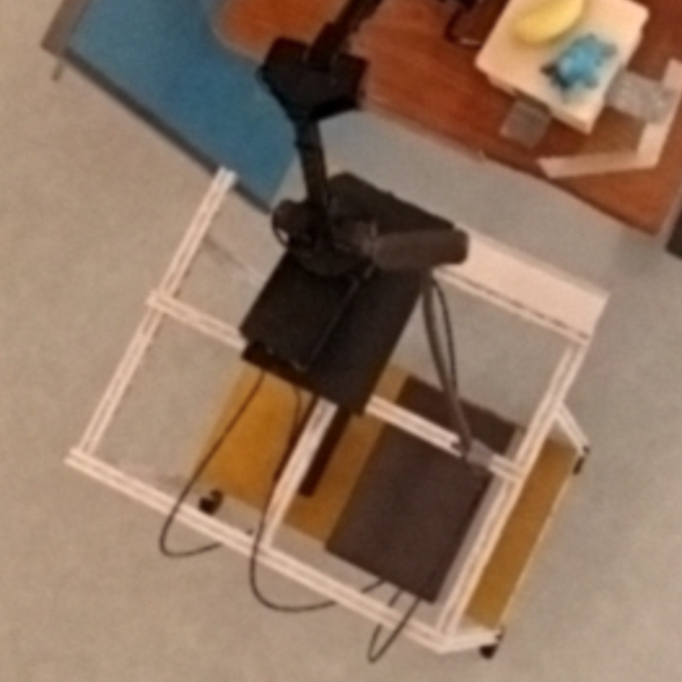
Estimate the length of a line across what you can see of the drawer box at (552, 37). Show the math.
Real size ≈ 15.1 cm
Edge pixels: (503, 10), (616, 72)
Size in the image = sqrt((616 - 503)^2 + (72 - 10)^2) = 129 px
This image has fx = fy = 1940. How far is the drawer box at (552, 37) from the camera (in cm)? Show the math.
Distance = focal length * real size / size in the image = 1940 * 15.1 / 129 = 227.1 cm
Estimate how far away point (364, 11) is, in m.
2.057
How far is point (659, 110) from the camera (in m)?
2.303
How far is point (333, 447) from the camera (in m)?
2.785
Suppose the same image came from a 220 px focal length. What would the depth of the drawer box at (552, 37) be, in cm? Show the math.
Distance = focal length * real size / size in the image = 220 * 15.1 / 129 = 25.8 cm
